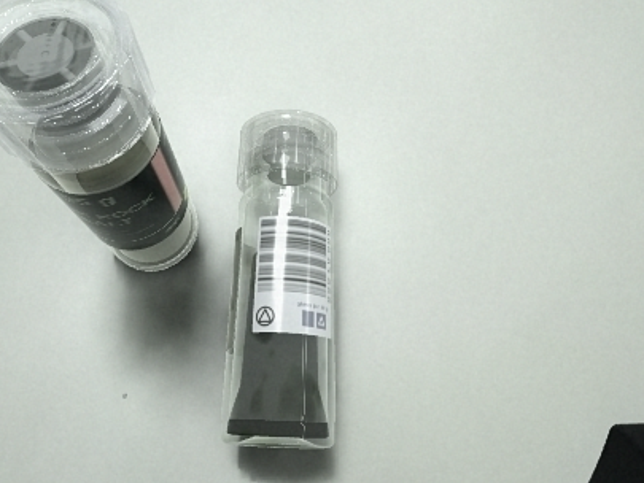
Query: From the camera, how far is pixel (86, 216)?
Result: roughly 6.6in
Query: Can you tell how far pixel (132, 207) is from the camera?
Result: roughly 6.6in
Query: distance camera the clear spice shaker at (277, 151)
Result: roughly 8.2in
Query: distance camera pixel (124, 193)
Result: roughly 6.1in
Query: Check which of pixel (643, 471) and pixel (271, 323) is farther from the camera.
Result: pixel (271, 323)
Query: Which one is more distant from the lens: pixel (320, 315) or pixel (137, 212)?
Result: pixel (320, 315)
